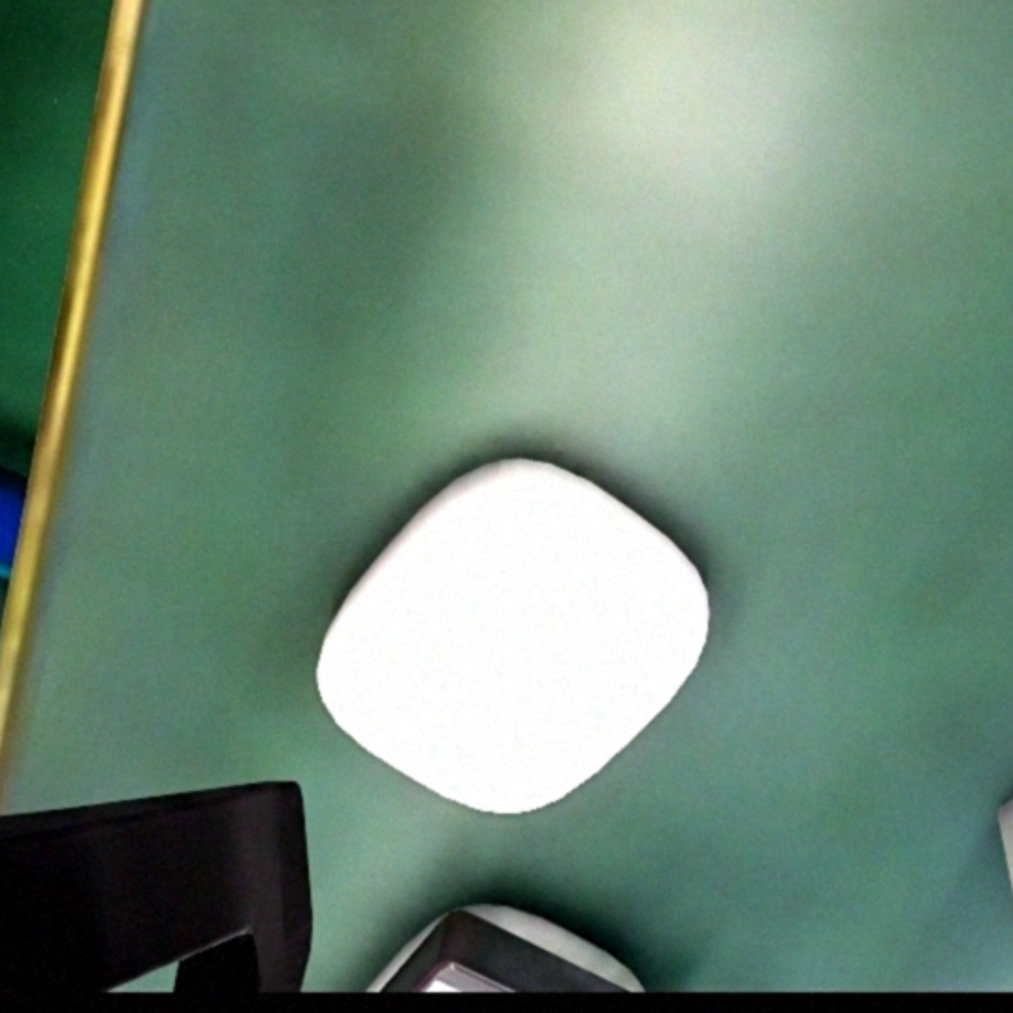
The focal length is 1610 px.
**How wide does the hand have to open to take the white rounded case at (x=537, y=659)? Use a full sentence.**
To fit around the white rounded case at (x=537, y=659), the fingers should spread 0.066m.

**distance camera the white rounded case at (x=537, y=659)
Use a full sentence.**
Along the camera's viewing axis, the white rounded case at (x=537, y=659) is 0.328m out.

